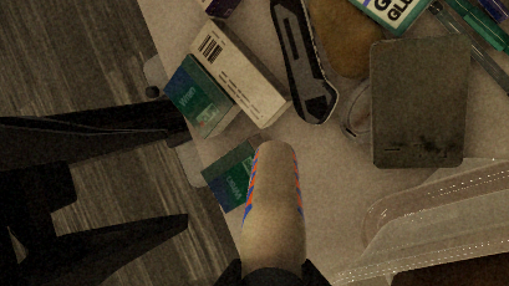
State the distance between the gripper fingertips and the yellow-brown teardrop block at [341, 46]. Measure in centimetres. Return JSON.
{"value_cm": 22.4}

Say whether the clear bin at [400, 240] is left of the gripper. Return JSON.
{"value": false}

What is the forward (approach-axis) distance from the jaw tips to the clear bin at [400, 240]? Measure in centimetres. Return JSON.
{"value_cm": 11.0}

